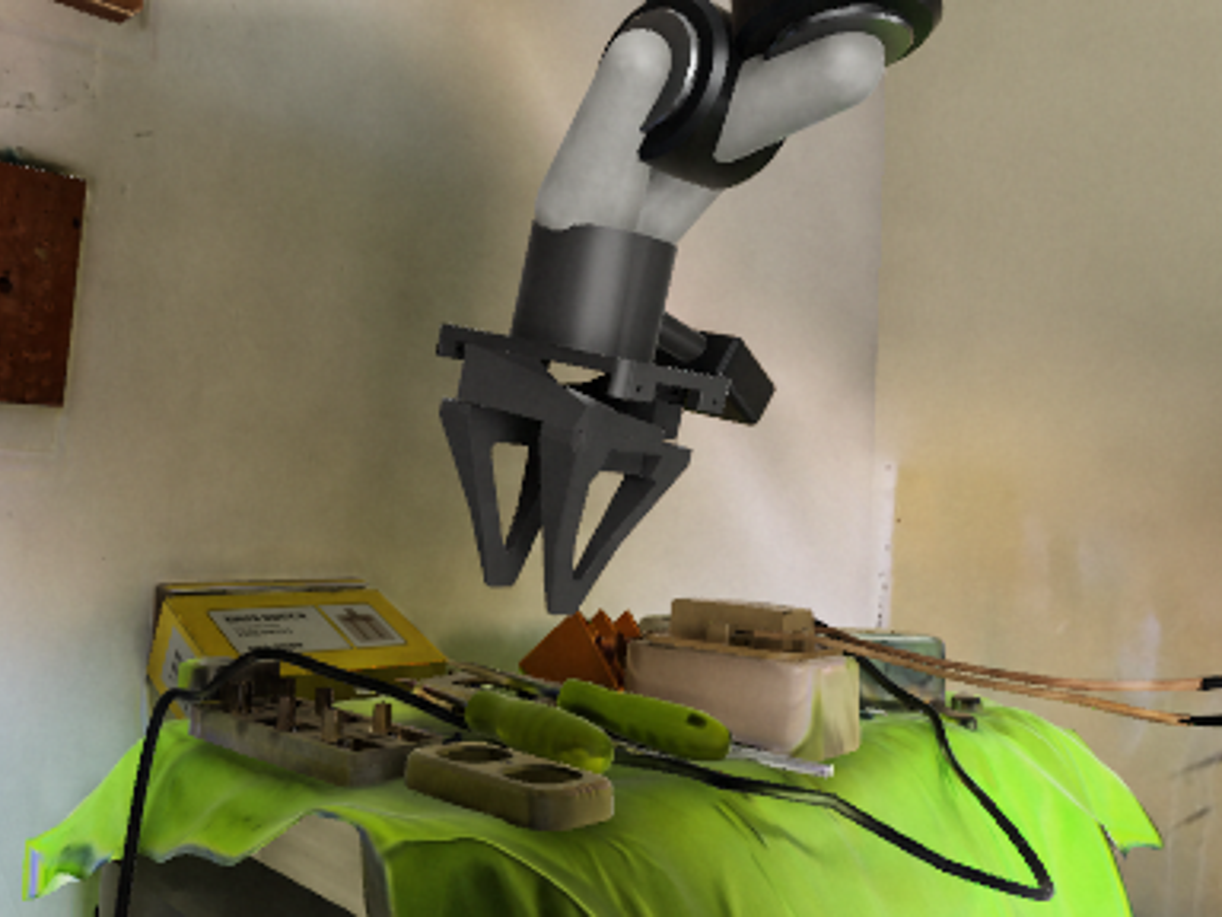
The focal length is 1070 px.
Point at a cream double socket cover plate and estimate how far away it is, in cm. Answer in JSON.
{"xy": [558, 791], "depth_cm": 39.5}
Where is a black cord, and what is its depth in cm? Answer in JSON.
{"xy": [618, 759], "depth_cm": 49.9}
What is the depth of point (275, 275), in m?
0.73
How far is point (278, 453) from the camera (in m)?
0.74
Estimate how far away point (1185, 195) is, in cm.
104.2
